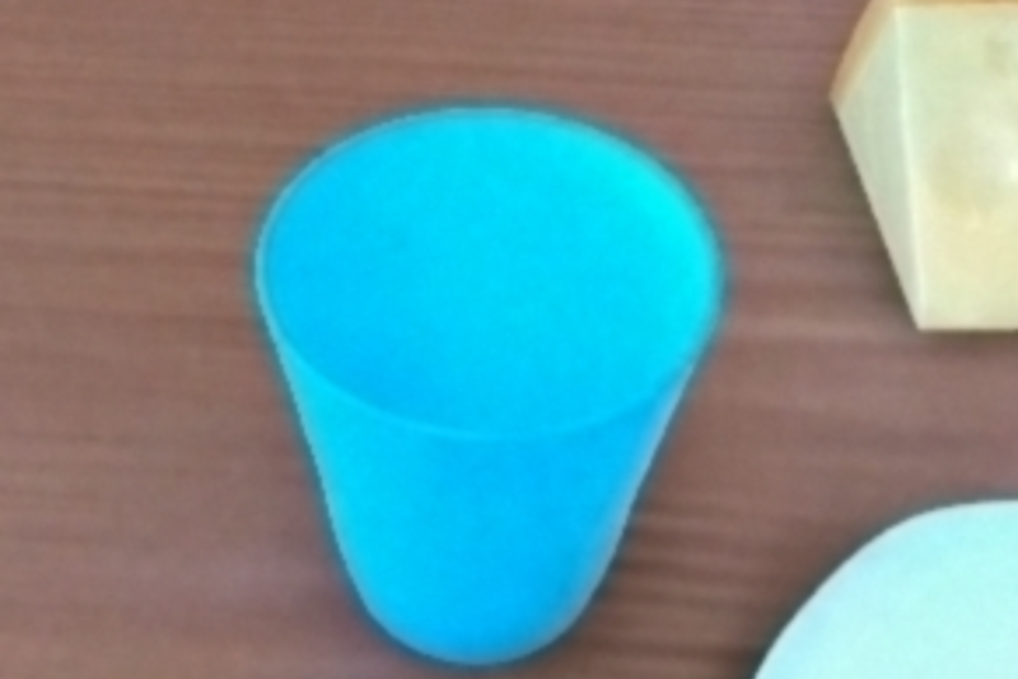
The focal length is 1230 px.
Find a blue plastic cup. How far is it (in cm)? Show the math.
Location: (474, 302)
Opposite edges: (354, 580), (558, 119)
Size in the image = √((558 - 354)² + (580 - 119)²) = 504 px
True size ≈ 5.4 cm
Distance from the camera = focal length × true size / size in the image = 1230 × 5.4 / 504 = 13.2 cm
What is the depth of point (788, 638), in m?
0.123
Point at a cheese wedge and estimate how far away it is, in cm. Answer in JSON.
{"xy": [977, 110], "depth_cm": 18.6}
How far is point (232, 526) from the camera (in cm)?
15.7
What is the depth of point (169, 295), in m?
0.184
